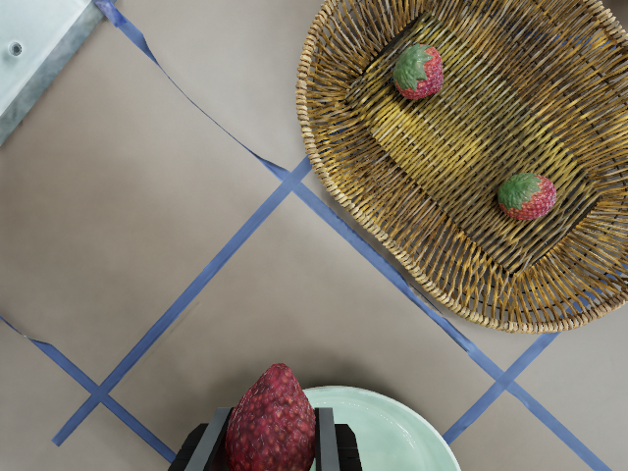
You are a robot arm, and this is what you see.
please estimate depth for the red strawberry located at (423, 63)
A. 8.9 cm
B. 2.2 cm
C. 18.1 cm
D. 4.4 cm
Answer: C
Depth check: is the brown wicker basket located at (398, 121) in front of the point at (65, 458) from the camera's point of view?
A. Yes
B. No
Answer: A
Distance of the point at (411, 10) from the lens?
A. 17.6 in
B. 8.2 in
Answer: B
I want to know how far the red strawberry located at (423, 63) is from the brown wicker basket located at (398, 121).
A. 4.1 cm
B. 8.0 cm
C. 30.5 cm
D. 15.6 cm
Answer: A
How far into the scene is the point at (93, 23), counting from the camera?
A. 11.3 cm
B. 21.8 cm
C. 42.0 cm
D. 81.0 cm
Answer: B
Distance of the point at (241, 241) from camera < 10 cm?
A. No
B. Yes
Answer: A
